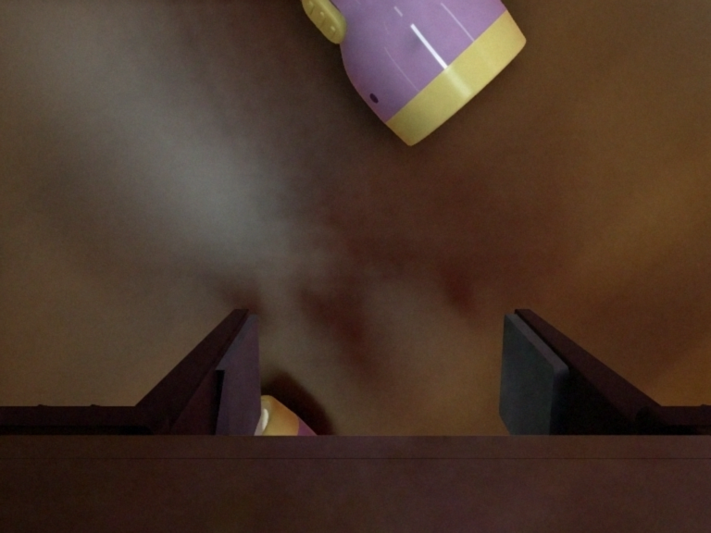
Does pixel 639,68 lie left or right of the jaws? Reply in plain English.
To line up with pixel 639,68, the gripper must shift right.
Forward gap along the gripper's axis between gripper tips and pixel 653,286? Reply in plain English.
Projected onto the approach axis, the distance from the fingertips to pixel 653,286 comes to 6.2 centimeters.
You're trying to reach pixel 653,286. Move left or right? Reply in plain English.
To reach pixel 653,286, the hand has to go right.
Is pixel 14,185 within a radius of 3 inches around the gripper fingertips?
no
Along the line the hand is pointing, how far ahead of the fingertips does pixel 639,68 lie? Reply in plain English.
The approach depth from the fingertips to pixel 639,68 is about 5.9 centimeters.
